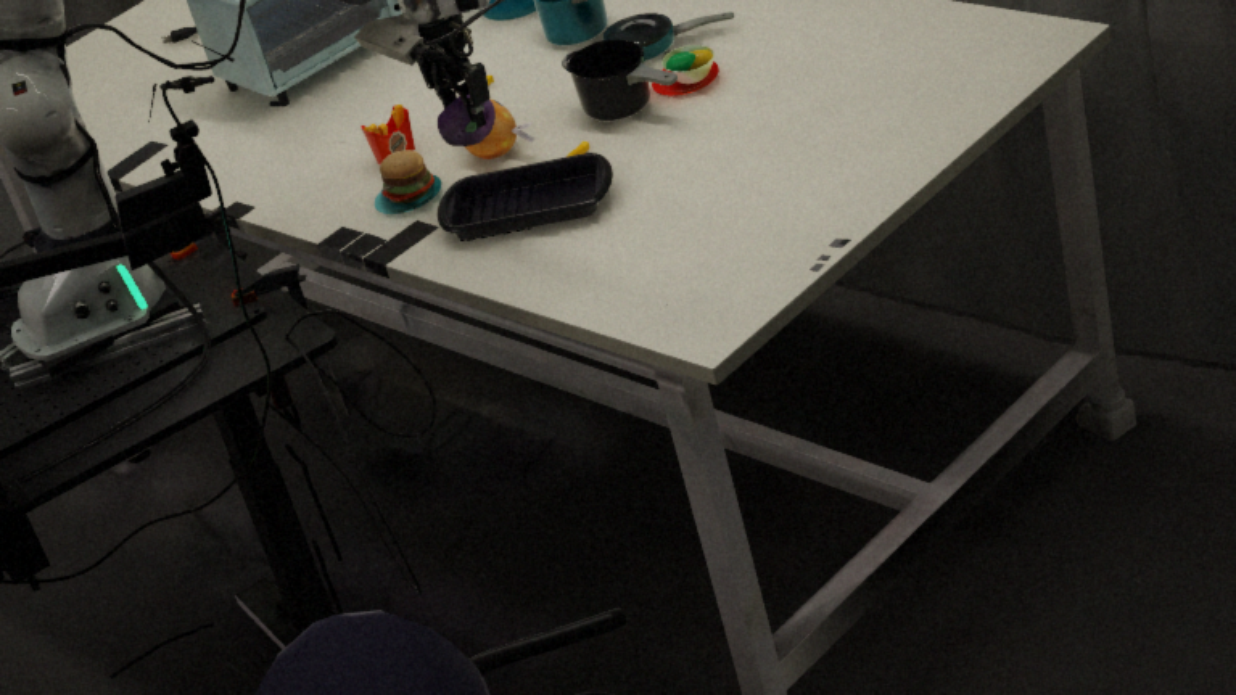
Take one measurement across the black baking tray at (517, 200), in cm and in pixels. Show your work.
Real size ≈ 25.4 cm
Endpoints: (438, 214), (611, 180)
Size in the image = √((611 − 438)² + (214 − 180)²) = 176 px
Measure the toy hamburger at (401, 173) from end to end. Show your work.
Real size ≈ 7.6 cm
Endpoints: (392, 154), (415, 200)
Size in the image = √((415 − 392)² + (200 − 154)²) = 51 px
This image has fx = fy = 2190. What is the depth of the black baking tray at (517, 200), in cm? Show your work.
Depth = focal length × real size ÷ size in the image = 2190 × 25.4 ÷ 176 = 316.1 cm
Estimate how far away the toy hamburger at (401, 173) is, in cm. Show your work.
Depth = focal length × real size ÷ size in the image = 2190 × 7.6 ÷ 51 = 326.4 cm
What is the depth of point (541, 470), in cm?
396.5
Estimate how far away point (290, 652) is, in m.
2.044
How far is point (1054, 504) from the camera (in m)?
3.559
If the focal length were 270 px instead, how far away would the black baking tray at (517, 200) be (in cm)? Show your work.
Depth = focal length × real size ÷ size in the image = 270 × 25.4 ÷ 176 = 39.0 cm
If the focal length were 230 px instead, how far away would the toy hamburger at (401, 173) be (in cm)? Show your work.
Depth = focal length × real size ÷ size in the image = 230 × 7.6 ÷ 51 = 34.3 cm
